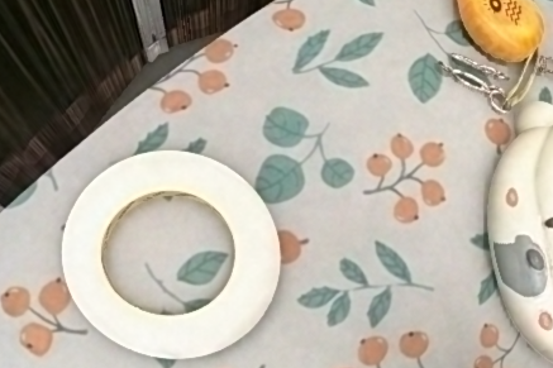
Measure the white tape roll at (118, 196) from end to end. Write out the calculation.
Physical size ≈ 13.5 cm
Opposite edges: (95, 178), (247, 331)
Size in the image = √((247 - 95)² + (331 - 178)²) = 216 px
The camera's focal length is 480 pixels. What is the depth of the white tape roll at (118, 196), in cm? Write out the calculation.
Depth = focal length · physical size / size in the image = 480 · 13.5 / 216 = 30.0 cm
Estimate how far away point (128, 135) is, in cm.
30.8
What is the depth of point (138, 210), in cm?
29.8
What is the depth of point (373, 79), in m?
0.330
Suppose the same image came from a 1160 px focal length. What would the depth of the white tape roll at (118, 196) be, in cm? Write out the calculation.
Depth = focal length · physical size / size in the image = 1160 · 13.5 / 216 = 72.5 cm
